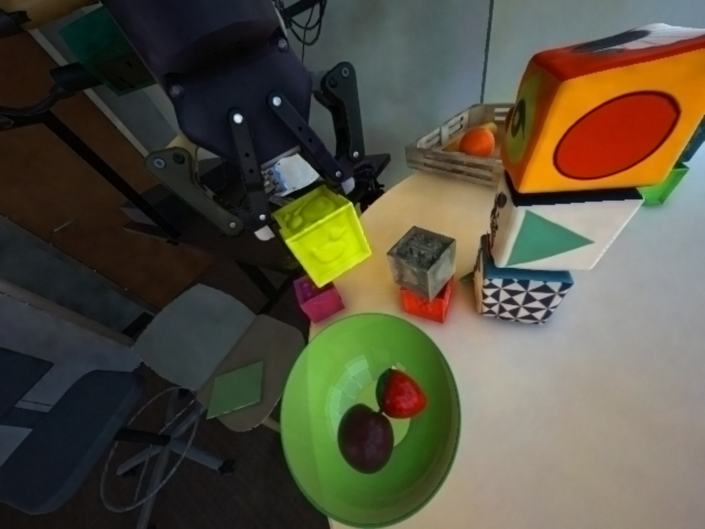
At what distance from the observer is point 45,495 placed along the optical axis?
28.72 inches

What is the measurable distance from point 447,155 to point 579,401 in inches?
18.30

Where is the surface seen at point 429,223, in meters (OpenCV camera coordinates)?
(0.150, -0.081, 0.437)

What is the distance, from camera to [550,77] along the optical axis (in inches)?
5.36

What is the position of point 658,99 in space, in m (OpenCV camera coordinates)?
(0.166, -0.090, 0.121)

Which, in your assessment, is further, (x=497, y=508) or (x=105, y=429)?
(x=105, y=429)

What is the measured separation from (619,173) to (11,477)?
1.769 metres

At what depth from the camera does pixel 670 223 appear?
0.300m

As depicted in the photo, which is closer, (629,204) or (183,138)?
(183,138)

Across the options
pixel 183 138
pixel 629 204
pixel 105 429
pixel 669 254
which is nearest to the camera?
pixel 183 138

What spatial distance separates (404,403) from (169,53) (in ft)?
0.933

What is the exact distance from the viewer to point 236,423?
0.903 meters

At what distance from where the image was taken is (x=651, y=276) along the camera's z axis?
0.263 metres

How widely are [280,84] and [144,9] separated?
0.059 metres

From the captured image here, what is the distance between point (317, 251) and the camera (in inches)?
6.78

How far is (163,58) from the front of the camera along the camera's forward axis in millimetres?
102

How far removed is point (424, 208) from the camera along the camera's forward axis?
47.1cm
